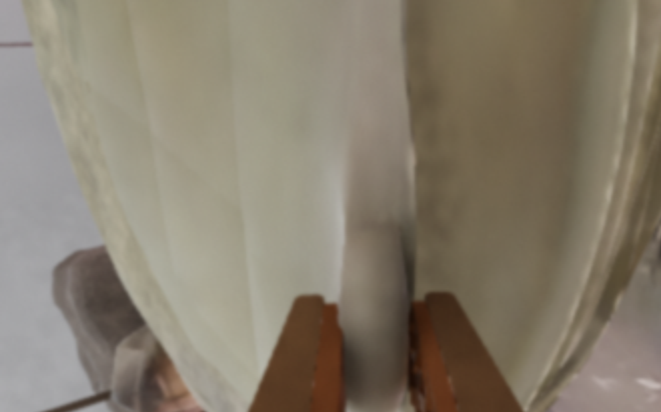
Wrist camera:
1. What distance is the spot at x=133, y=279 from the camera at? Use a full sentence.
The spot at x=133, y=279 lies at roughly 335 mm from the camera.
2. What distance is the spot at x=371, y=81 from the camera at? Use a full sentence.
The spot at x=371, y=81 lies at roughly 67 mm from the camera.
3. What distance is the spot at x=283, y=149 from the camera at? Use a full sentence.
The spot at x=283, y=149 lies at roughly 114 mm from the camera.
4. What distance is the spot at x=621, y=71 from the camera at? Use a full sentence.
The spot at x=621, y=71 lies at roughly 70 mm from the camera.
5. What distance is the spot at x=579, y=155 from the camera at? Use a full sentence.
The spot at x=579, y=155 lies at roughly 77 mm from the camera.
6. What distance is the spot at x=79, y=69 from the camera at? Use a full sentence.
The spot at x=79, y=69 lies at roughly 297 mm from the camera.
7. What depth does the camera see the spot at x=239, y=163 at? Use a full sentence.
The distance from the camera to the spot at x=239, y=163 is 153 mm.
